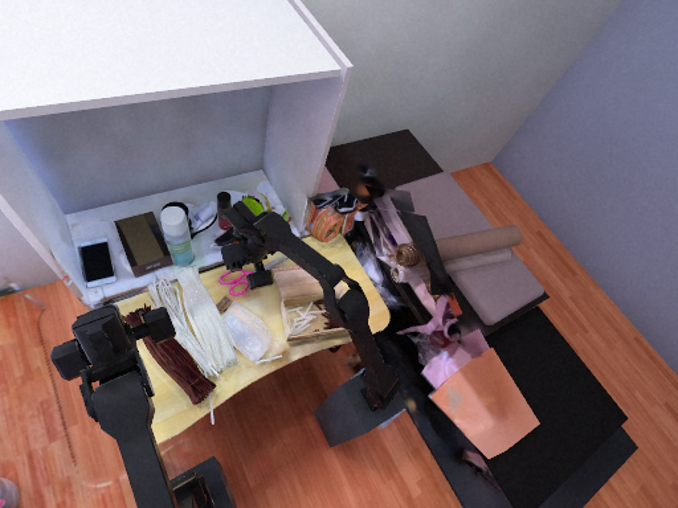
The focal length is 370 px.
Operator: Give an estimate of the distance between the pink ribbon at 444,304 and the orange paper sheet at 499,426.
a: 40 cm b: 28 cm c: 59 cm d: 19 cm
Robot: a
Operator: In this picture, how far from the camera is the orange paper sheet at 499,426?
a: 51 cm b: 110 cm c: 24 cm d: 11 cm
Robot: b
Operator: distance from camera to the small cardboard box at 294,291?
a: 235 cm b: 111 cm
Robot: b
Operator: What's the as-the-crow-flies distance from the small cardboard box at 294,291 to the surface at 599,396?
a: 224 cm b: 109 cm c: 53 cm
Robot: b
